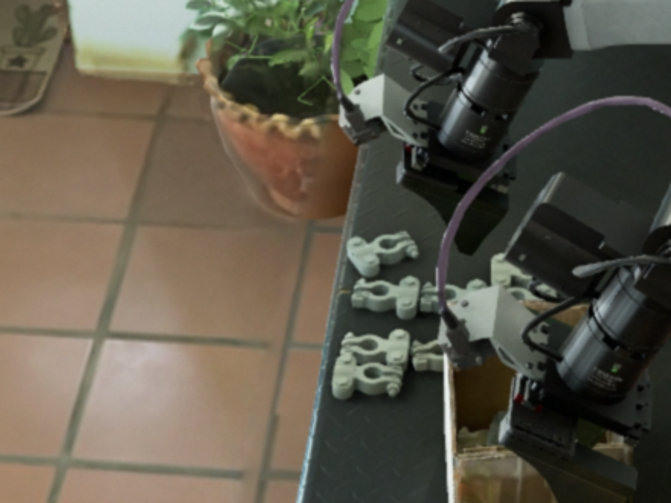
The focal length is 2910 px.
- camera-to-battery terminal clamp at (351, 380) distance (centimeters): 262
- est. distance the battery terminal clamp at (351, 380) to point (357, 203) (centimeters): 28
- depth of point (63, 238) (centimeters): 442
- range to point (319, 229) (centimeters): 443
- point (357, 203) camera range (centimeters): 285
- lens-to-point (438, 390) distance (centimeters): 263
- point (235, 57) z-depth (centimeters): 428
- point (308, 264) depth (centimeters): 436
